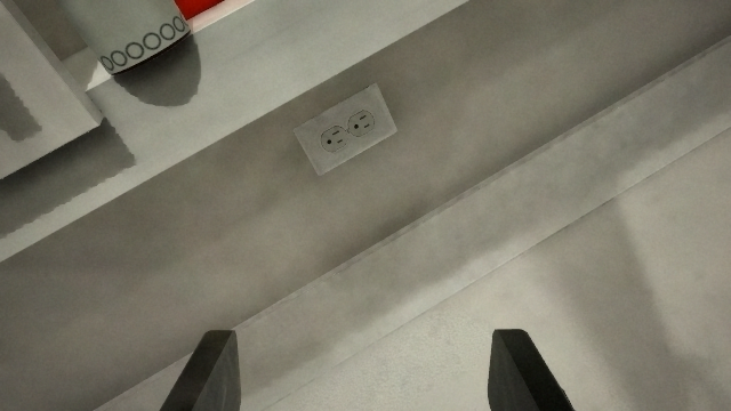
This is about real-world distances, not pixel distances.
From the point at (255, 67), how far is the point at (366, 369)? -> Approximately 57.7 centimeters.
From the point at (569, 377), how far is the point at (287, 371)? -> Approximately 39.3 centimeters.
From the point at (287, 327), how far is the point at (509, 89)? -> Approximately 45.3 centimeters.
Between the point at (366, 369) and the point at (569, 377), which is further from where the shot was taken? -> The point at (366, 369).
